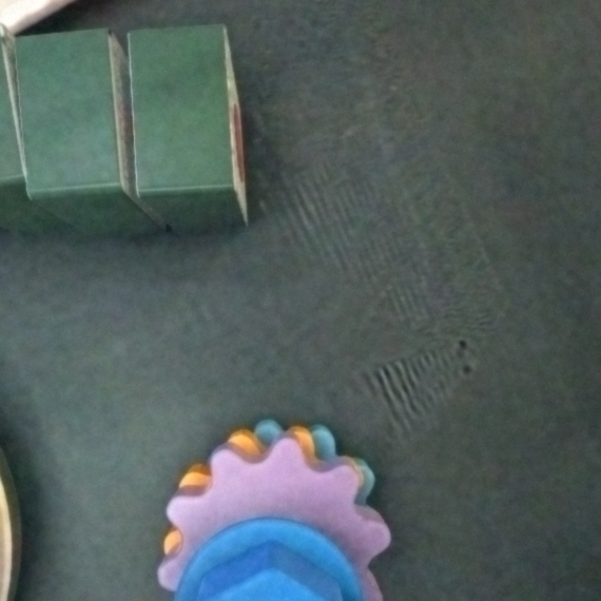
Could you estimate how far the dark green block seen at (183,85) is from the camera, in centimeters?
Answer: 10.0 cm
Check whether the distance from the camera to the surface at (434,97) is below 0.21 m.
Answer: yes
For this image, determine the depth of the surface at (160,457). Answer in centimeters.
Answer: 12.8 cm
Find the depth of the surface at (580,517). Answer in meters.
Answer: 0.132 m
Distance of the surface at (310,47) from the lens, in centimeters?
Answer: 14.2 cm
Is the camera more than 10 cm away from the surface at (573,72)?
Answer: yes
